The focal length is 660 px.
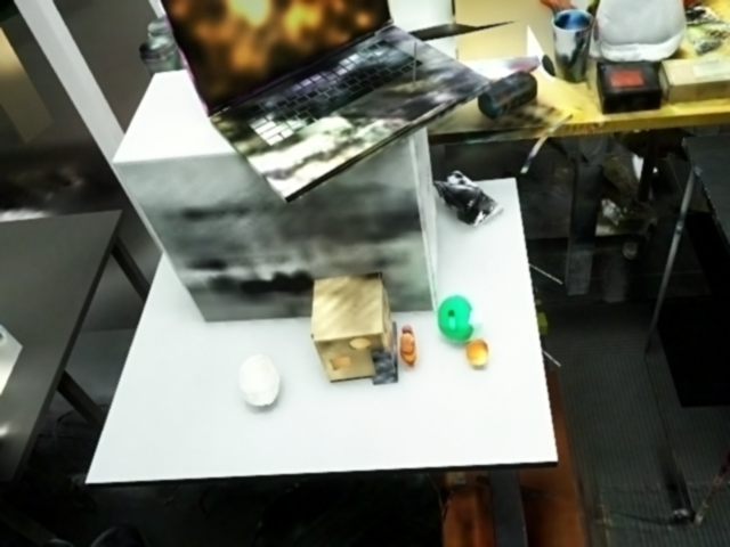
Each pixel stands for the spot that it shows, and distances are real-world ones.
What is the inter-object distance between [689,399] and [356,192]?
120.6 centimetres

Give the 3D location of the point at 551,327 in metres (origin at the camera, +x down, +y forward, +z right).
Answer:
(0.161, 1.974, 0.554)

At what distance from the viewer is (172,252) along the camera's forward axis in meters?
1.190

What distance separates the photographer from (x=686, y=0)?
55.42 inches

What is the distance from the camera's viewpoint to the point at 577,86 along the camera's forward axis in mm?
1452

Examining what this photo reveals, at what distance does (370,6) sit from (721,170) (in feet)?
2.369

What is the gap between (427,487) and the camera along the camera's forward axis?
1.434 m

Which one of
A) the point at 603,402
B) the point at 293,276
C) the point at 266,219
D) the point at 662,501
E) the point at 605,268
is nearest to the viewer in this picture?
the point at 266,219

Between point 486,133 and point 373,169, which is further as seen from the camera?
point 486,133

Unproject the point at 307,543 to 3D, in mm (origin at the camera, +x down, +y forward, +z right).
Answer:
(545, 1341, -116)

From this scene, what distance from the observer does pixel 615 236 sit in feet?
7.100

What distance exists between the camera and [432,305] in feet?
4.121

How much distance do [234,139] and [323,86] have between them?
0.561ft

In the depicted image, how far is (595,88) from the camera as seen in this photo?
1.436m

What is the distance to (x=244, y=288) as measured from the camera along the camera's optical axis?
125.5 centimetres

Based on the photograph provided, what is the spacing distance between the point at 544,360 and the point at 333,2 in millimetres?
1225

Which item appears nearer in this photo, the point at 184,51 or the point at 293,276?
the point at 184,51
